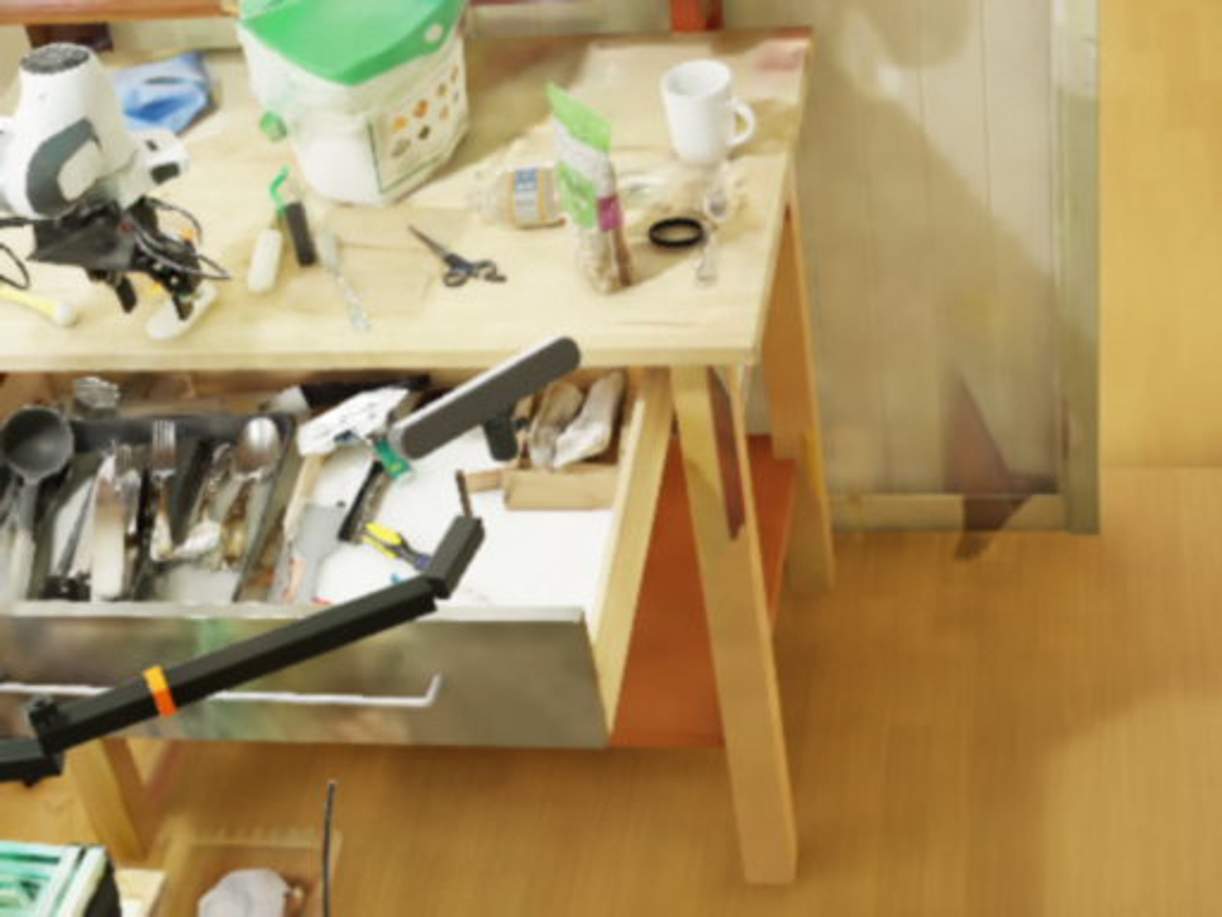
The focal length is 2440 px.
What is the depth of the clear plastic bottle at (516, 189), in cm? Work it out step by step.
Physical span ≈ 6.5 cm
Endpoints: (513, 167), (521, 224)
Span in the image = √((521 − 513)² + (224 − 167)²) = 58 px
Distance = focal length × physical span ÷ span in the image = 2440 × 6.5 ÷ 58 = 273.4 cm
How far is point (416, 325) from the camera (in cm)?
266.5
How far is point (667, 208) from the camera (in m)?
2.777
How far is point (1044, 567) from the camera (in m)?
3.540
